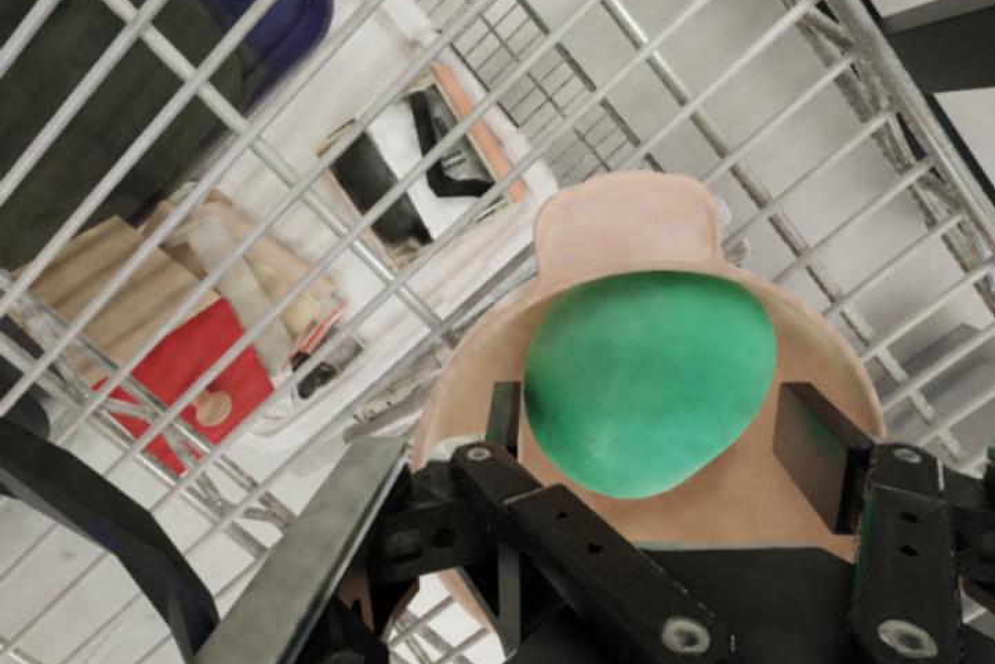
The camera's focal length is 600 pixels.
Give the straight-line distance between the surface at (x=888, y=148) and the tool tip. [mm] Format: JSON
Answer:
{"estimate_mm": 119}
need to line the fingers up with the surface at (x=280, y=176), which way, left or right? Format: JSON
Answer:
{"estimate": "left"}
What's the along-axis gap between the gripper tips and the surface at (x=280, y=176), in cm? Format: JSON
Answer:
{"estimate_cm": 3}
